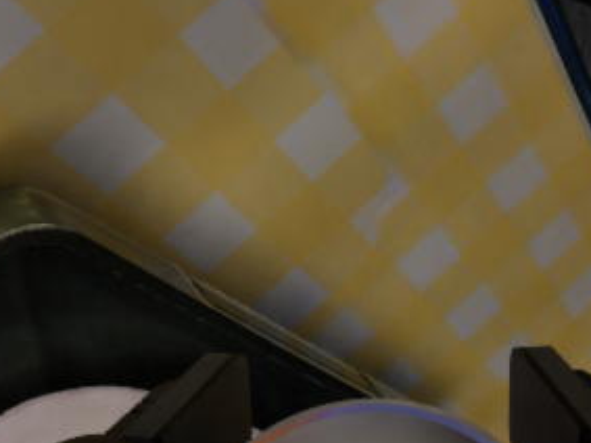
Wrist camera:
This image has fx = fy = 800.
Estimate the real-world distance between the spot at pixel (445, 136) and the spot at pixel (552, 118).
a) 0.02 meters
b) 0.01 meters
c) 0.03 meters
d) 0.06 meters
d) 0.06 meters
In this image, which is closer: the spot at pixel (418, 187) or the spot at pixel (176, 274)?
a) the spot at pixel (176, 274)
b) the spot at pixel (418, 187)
a) the spot at pixel (176, 274)
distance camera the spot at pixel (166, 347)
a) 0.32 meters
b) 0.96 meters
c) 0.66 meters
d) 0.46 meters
a) 0.32 meters
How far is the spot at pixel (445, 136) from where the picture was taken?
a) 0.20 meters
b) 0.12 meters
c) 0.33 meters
c) 0.33 meters
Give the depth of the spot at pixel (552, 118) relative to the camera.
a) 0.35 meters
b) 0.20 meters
a) 0.35 meters
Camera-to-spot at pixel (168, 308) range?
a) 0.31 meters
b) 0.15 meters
a) 0.31 meters
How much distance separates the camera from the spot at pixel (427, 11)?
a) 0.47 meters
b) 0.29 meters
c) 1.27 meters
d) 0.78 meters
b) 0.29 meters
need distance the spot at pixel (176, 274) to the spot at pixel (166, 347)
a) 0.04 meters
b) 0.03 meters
a) 0.04 meters
